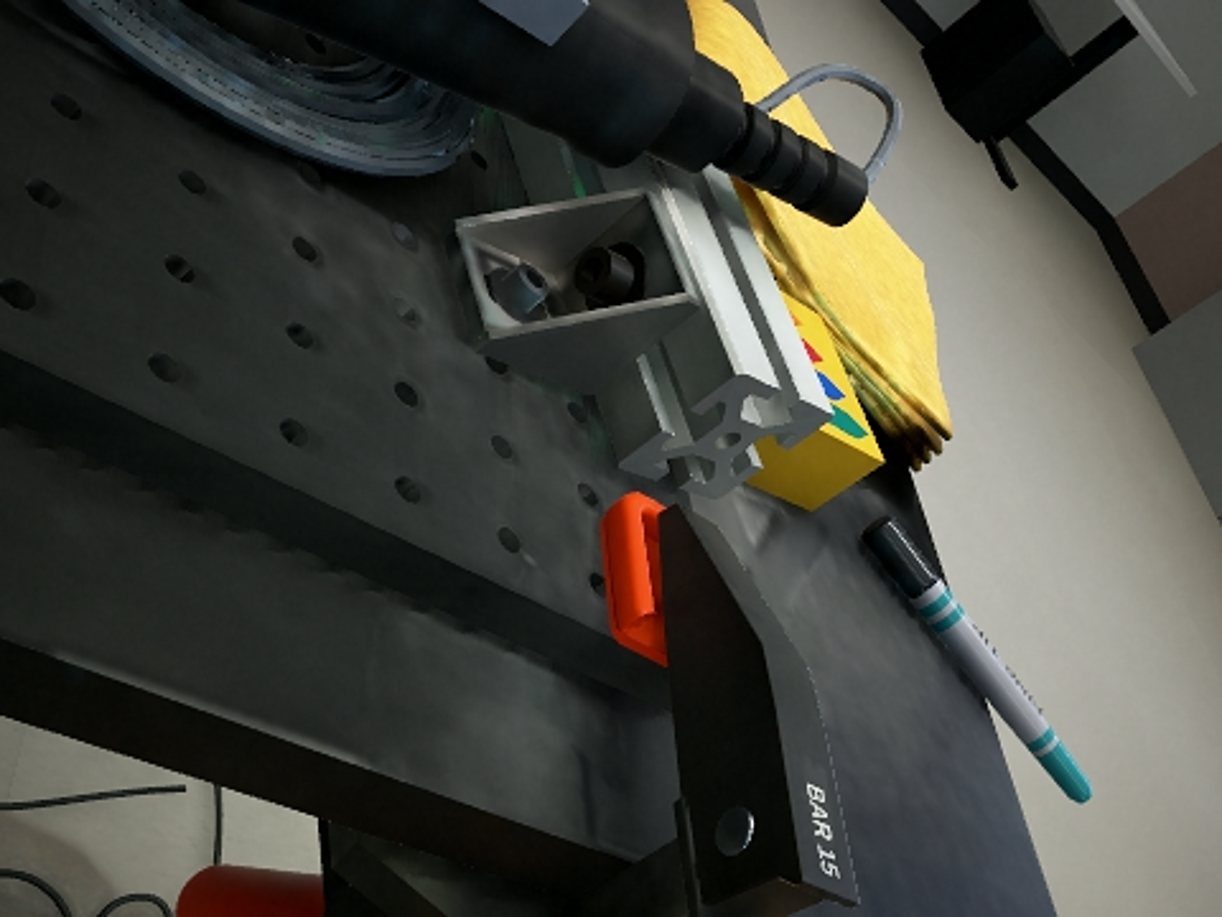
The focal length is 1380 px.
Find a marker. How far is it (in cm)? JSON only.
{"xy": [879, 533], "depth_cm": 43.5}
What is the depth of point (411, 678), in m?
0.252
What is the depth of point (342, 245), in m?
0.289
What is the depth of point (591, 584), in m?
0.295
